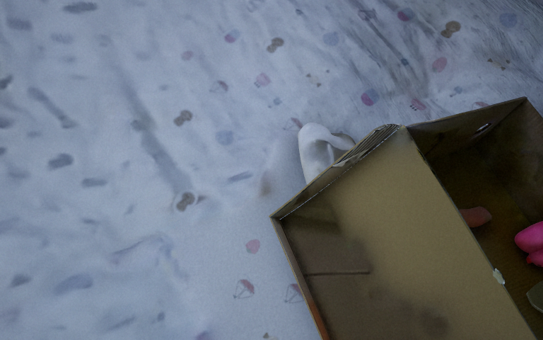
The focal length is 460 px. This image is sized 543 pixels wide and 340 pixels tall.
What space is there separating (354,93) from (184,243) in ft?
0.97

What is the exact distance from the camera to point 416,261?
1.416 feet

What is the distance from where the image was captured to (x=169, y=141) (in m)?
0.62

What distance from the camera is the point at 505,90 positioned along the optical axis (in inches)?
23.51

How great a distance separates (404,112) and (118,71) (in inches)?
15.92

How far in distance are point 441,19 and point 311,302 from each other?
17.04 inches

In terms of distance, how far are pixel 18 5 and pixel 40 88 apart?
0.525 feet

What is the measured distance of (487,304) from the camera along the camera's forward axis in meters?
0.39

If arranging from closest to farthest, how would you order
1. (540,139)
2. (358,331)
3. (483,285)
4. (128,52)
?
1. (483,285)
2. (358,331)
3. (540,139)
4. (128,52)

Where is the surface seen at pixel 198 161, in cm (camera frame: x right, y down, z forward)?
(-9.5, -1.1, 60.1)

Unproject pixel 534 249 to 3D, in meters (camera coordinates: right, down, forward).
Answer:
(0.286, 0.086, 0.504)

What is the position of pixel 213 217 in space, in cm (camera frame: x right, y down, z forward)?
(-7.2, 5.9, 57.4)

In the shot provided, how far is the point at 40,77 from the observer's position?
69.0 centimetres

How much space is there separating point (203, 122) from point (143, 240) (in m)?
0.17

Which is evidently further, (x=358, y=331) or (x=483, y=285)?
(x=358, y=331)

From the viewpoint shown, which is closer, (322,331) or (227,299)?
(322,331)

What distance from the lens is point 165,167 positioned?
61.0 cm

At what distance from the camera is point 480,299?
39.4cm

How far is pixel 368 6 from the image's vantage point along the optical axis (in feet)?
2.20

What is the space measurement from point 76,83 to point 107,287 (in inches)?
11.92

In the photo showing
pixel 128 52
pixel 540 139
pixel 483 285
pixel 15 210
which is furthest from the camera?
pixel 128 52

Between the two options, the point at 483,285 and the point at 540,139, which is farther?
the point at 540,139

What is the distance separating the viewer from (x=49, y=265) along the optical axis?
1.873ft
